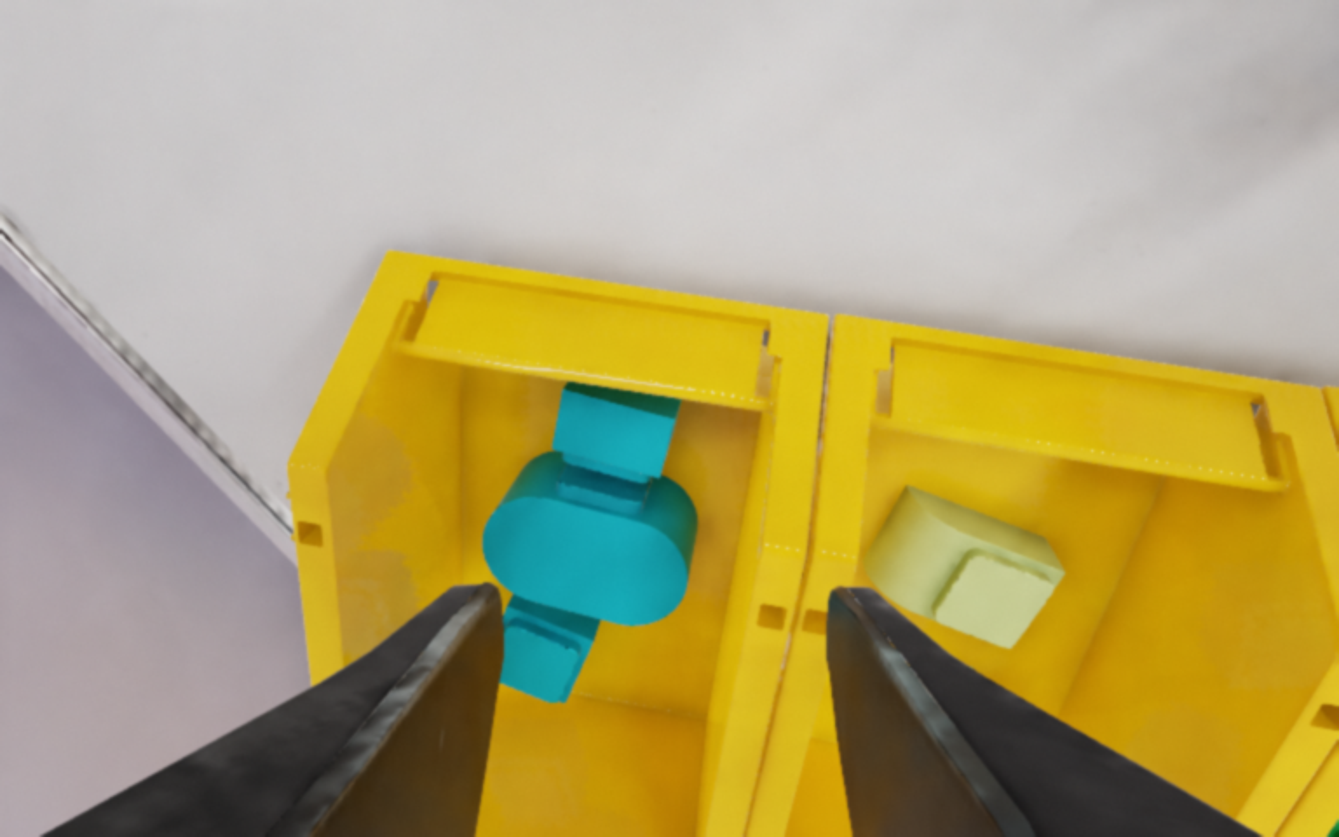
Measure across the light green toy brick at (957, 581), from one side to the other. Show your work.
Real span ≈ 3.7 cm
Edges: (942, 623), (984, 514)
Span in the image = √((984 - 942)² + (623 - 514)²) = 117 px
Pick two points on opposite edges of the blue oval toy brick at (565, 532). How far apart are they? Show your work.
Real span ≈ 6.1 cm
Edges: (491, 515), (691, 561)
Span in the image = √((691 - 491)² + (561 - 515)²) = 205 px
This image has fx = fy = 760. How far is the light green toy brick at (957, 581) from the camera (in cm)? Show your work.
Distance from the camera = focal length × real span / span in the image = 760 × 3.7 / 117 = 24.0 cm
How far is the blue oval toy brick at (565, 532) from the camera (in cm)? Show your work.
Distance from the camera = focal length × real span / span in the image = 760 × 6.1 / 205 = 22.6 cm
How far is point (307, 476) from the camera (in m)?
0.17
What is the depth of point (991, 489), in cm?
23.6
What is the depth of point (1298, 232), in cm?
19.9
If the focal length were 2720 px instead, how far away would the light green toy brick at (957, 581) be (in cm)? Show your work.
Distance from the camera = focal length × real span / span in the image = 2720 × 3.7 / 117 = 86.0 cm
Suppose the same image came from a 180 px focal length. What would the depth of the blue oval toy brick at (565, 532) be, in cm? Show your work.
Distance from the camera = focal length × real span / span in the image = 180 × 6.1 / 205 = 5.4 cm
